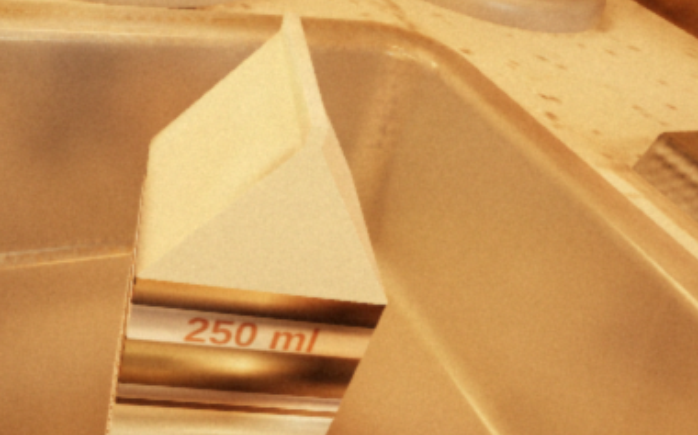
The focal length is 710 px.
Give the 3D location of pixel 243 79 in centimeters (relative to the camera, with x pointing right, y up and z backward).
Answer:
(-1.8, 2.3, -11.8)

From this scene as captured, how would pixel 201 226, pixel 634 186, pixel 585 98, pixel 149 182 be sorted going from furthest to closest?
pixel 585 98 > pixel 634 186 > pixel 149 182 > pixel 201 226

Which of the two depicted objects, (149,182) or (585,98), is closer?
(149,182)

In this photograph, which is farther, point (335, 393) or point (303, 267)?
point (335, 393)

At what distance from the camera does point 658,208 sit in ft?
0.622

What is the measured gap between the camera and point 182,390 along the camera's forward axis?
0.390 feet

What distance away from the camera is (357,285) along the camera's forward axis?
0.360ft

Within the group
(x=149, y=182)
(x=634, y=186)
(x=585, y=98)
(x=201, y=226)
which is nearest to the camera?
(x=201, y=226)

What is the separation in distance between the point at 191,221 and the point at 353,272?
0.026m

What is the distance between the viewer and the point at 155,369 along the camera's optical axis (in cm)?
11.5

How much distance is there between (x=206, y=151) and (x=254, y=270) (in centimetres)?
2.1

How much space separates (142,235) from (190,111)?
0.028 m

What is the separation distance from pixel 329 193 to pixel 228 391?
4.5 centimetres

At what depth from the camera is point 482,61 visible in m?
0.238

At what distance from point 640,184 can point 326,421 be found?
117mm

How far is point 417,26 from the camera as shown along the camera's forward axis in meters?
0.246

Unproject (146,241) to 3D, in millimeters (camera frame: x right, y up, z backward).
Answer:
(-31, -4, -106)

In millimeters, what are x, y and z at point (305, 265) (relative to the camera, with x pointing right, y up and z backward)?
(-7, -7, -105)

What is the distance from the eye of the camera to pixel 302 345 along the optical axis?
117 mm

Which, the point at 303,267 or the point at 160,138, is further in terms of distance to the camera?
the point at 160,138

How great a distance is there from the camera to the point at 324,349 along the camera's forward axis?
118 mm

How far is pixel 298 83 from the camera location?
0.330ft
